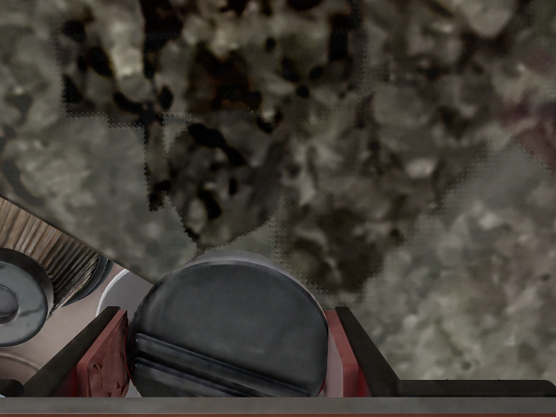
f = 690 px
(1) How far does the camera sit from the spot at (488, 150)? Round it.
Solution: 9 in
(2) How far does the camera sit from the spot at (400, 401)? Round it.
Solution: 4 in
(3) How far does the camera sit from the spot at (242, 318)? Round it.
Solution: 7 in
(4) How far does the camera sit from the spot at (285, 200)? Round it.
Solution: 9 in
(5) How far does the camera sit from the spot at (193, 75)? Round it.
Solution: 8 in
